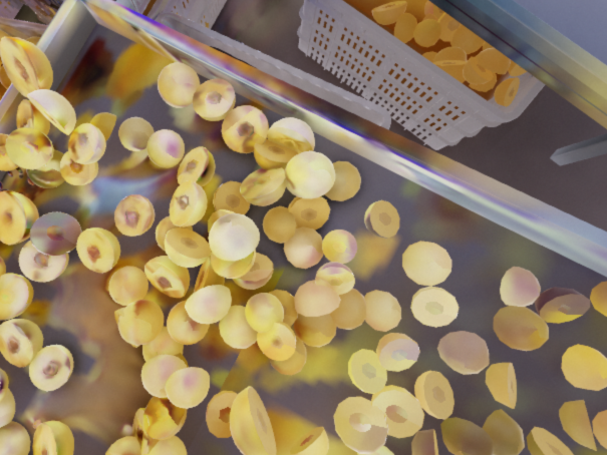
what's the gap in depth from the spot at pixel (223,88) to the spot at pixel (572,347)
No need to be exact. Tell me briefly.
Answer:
About 8 cm.
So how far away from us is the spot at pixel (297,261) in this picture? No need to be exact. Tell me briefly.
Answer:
It's about 46 cm away.
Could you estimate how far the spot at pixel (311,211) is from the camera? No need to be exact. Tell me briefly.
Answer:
47 cm from the camera.
